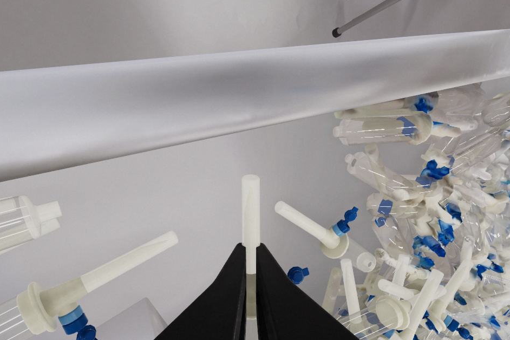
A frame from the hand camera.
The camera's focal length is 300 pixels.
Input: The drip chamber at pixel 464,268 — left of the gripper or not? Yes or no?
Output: No
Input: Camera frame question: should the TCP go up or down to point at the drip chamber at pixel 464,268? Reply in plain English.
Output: Down, in its own frame.
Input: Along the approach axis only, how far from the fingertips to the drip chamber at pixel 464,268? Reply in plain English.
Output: Something like 5.7 cm.
